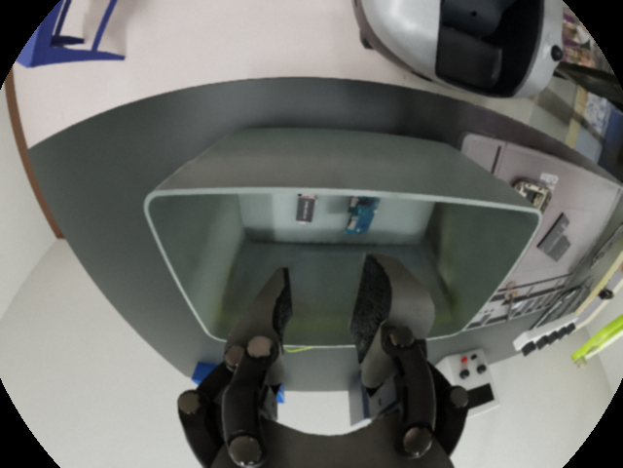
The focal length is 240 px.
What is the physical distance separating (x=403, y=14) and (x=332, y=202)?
45.2cm

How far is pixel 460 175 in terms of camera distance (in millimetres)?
85

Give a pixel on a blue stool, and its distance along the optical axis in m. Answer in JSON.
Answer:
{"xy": [111, 56], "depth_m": 0.460}

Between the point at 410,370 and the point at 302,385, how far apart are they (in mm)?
539

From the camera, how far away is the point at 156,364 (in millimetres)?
582

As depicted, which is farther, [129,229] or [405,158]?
[129,229]

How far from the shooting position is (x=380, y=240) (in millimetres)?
195

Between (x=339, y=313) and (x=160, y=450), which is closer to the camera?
(x=339, y=313)

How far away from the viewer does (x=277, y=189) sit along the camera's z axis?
0.218ft

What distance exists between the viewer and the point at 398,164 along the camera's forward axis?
0.287 feet

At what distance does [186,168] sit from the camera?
80 millimetres

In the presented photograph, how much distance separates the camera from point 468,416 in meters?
0.28

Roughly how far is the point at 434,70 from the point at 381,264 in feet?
1.80

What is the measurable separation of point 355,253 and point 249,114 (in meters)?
0.13

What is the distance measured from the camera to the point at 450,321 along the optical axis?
0.452 ft

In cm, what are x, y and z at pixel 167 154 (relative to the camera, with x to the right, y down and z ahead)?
(-10.7, -5.9, 14.8)

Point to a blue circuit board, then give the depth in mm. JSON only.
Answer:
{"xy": [361, 209], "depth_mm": 170}

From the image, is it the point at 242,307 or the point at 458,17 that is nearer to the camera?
the point at 242,307

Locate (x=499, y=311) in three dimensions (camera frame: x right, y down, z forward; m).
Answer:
(0.316, 0.130, 0.294)
